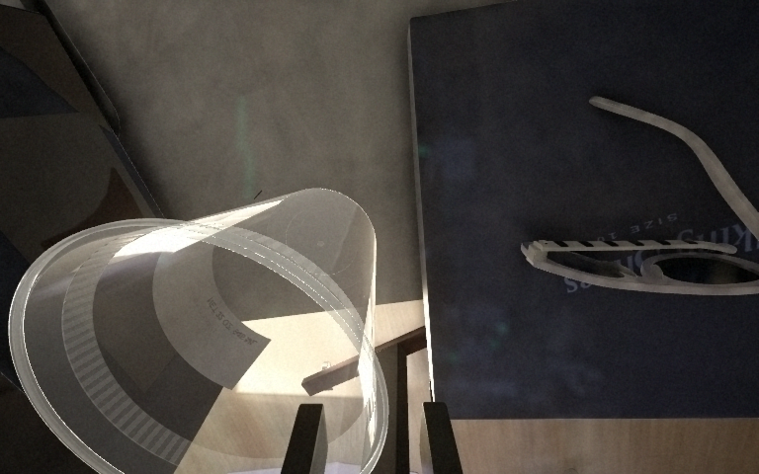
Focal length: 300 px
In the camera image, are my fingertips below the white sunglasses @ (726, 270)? Yes.
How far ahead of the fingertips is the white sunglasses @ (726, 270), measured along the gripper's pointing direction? About 2.8in along the axis.
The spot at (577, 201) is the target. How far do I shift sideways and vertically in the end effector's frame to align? Go 4.6in right and 1.9in up.
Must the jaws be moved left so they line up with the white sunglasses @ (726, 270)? no
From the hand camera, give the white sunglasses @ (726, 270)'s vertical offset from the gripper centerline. Nudge it 0.8in up.
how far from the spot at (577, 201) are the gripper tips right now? My estimate: 6.3in.
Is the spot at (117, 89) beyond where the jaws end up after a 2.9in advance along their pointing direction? yes
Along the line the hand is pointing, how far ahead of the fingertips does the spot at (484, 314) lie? 4.0in forward.
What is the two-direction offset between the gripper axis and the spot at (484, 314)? Shift 2.9in right and 1.1in down.
